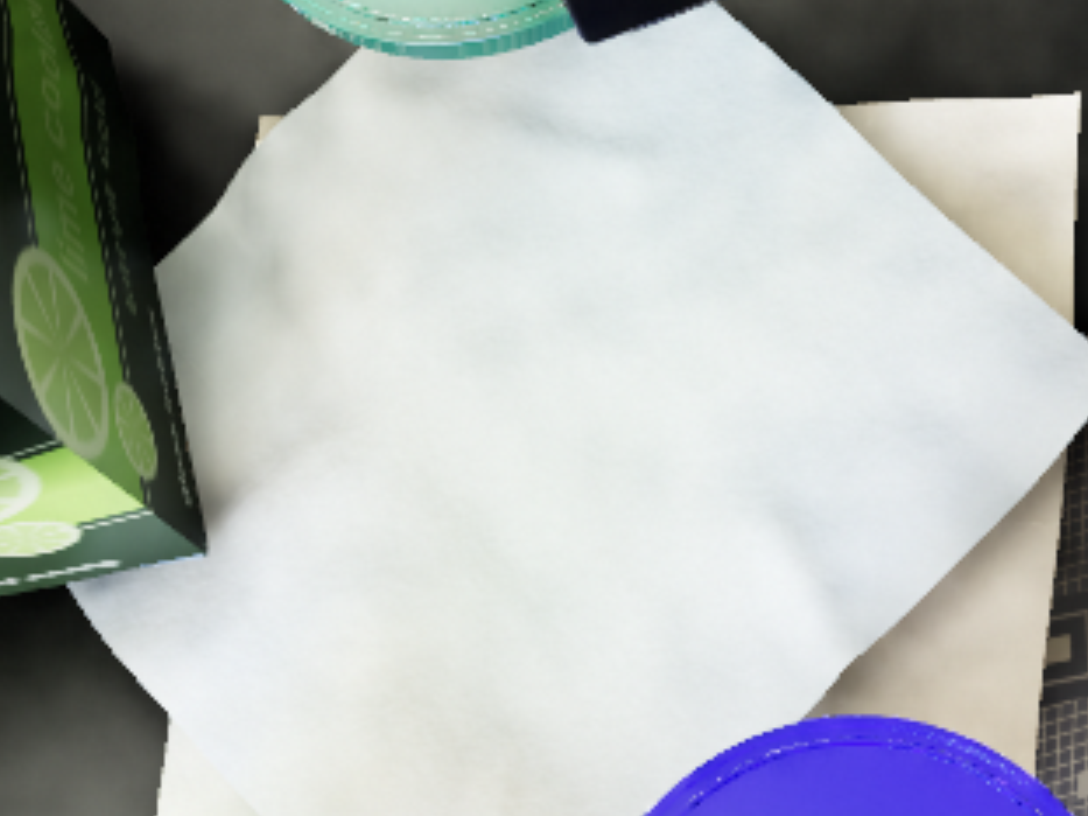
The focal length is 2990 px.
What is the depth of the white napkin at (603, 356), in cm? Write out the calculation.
Real size ≈ 16.7 cm
Edges: (204, 756), (842, 117)
Size in pixels = √((842 − 204)² + (756 − 117)²) = 903 px
Distance from the camera = focal length × real size ÷ size in pixels = 2990 × 16.7 ÷ 903 = 55.3 cm
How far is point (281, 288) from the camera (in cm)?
58.9
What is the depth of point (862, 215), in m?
0.566
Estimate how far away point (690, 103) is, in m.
0.585
